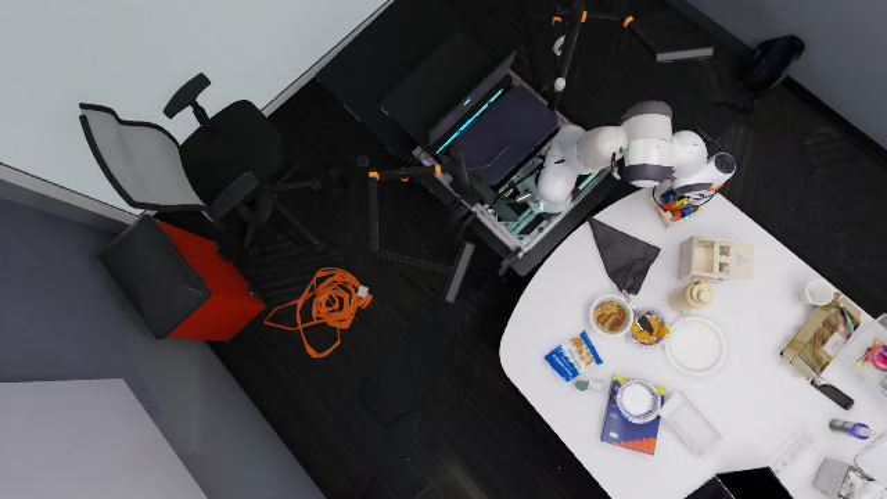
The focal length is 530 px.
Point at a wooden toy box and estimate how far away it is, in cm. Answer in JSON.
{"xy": [703, 254], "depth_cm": 200.0}
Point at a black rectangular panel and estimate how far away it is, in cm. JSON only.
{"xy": [448, 86], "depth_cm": 198.9}
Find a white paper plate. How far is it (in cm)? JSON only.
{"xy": [693, 358], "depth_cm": 194.6}
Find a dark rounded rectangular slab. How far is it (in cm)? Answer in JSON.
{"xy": [516, 114], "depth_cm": 191.6}
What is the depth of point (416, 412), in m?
2.73
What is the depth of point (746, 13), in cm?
267.8
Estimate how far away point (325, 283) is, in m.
2.91
